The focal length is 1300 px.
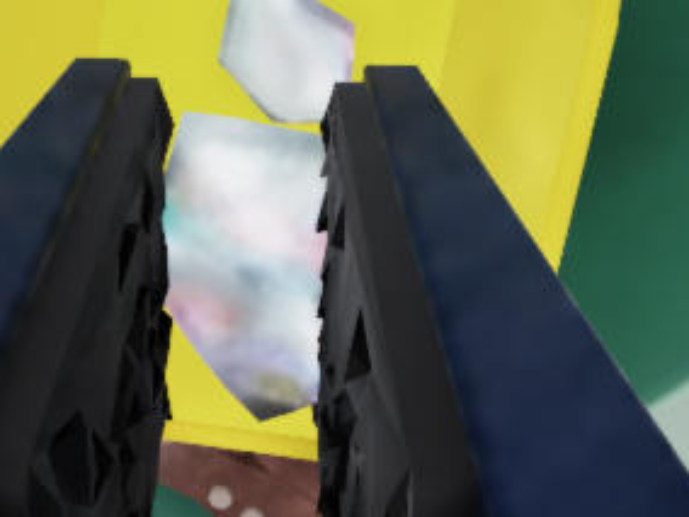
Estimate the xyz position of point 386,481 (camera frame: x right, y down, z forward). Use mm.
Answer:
(1, 7, 42)

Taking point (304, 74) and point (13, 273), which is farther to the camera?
point (304, 74)

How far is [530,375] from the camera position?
0.044 metres

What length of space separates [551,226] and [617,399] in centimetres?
7.2

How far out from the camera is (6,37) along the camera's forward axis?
0.113 meters

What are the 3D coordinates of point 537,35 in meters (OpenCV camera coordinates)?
(0.018, -0.021, 0.121)

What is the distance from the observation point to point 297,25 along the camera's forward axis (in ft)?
0.506

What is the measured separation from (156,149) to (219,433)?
4.9 centimetres

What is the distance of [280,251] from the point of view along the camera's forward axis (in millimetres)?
85

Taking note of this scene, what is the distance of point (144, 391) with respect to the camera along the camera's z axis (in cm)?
7.0

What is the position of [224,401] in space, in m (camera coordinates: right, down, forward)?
(-0.011, 0.014, 0.123)

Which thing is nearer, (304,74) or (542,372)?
(542,372)

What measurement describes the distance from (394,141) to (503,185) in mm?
59

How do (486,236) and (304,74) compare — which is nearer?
(486,236)

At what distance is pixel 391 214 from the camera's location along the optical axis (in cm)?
6.1

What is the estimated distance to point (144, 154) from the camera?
7.1cm

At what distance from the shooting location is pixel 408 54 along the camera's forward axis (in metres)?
0.161

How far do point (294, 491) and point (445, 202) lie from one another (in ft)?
0.397

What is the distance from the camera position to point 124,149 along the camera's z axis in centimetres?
6.9
